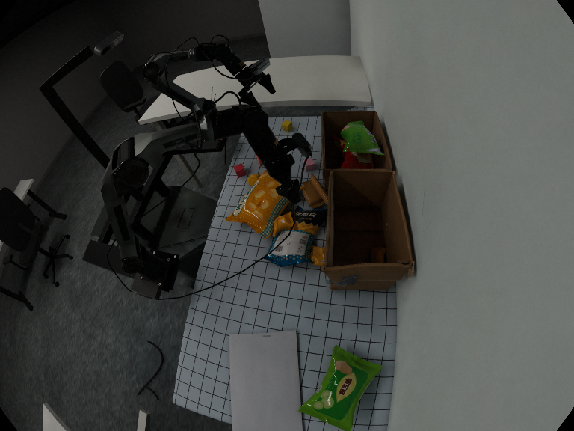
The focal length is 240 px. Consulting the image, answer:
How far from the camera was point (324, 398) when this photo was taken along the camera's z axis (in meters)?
0.438

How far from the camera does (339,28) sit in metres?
1.611

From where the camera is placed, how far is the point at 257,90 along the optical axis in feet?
3.785

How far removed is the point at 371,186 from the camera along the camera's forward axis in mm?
666

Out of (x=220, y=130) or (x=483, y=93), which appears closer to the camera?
(x=483, y=93)

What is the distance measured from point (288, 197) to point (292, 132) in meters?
0.563

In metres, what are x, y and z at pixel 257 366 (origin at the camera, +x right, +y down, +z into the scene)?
(-0.080, 0.406, 0.550)

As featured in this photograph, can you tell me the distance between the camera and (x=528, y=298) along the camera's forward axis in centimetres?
13.0

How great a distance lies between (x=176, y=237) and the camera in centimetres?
93.9

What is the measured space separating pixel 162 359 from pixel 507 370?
5.642ft

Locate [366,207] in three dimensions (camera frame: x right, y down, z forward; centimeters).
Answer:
(26.3, -2.6, 75.5)

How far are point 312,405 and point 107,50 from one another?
96.9cm

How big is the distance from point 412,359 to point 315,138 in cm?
87.5

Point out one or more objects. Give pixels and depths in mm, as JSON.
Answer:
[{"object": "brown cardboard box", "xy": [359, 221], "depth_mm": 730}, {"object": "green snack bag", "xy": [330, 401], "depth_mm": 427}]

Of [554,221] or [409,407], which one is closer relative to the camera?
[554,221]

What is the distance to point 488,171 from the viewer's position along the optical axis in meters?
0.214

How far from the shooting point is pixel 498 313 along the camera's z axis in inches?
6.74

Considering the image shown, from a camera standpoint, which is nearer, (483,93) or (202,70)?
(483,93)
